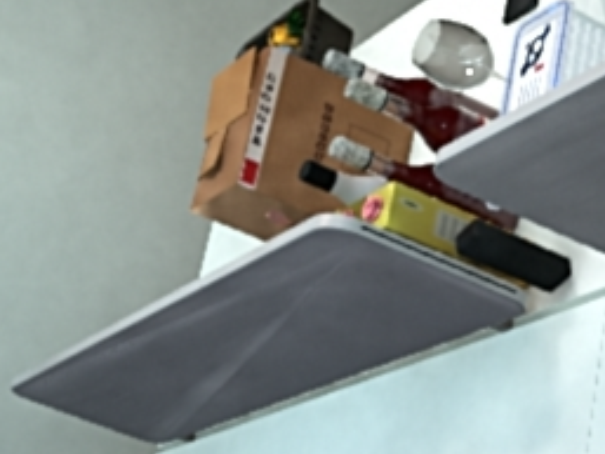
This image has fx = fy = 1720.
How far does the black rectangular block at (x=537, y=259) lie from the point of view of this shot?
Approximately 2.29 m.
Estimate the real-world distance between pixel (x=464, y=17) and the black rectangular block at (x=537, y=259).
Approximately 0.73 m.
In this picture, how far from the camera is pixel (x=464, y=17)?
Approximately 2.89 m.
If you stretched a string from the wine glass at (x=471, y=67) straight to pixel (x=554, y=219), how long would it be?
Approximately 0.47 m.
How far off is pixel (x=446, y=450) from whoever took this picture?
Approximately 2.44 m.
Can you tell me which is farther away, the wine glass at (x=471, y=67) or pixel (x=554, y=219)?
The wine glass at (x=471, y=67).
